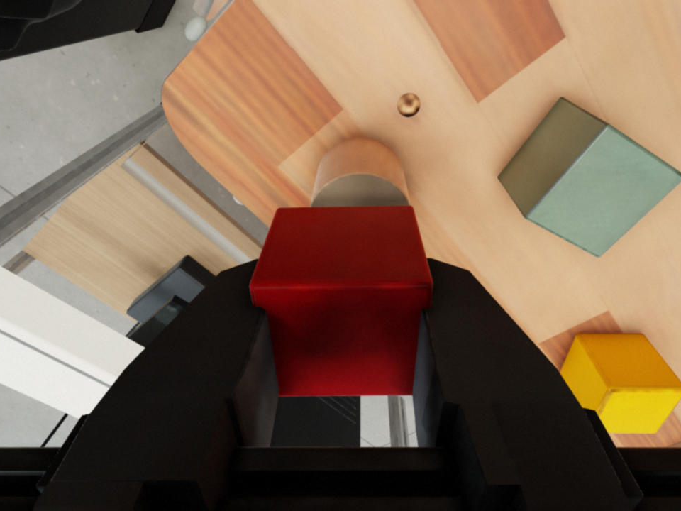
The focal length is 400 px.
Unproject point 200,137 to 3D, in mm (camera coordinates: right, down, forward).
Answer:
(-45, -38, 131)

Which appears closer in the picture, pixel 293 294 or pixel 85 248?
pixel 293 294

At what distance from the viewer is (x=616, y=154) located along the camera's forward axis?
0.099 metres

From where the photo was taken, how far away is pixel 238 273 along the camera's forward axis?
79mm

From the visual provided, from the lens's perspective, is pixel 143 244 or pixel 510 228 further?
pixel 143 244

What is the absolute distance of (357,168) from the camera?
10.7 centimetres

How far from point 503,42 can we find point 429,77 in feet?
0.071

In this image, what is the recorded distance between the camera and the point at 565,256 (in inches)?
5.93

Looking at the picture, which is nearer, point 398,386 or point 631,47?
point 398,386

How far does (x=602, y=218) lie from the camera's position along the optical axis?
0.358 ft

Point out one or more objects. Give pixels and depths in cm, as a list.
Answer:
- green cube [557,166]: 10.6 cm
- red cube [319,291]: 6.7 cm

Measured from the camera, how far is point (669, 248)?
0.481 ft

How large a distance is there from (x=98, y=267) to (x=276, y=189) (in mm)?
602

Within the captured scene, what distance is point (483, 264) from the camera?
154mm

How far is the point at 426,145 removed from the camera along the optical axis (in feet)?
0.424

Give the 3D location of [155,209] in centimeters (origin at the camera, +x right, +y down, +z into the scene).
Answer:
(-25.5, -6.4, 57.0)

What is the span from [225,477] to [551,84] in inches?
5.02

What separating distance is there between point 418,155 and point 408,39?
3.4 cm
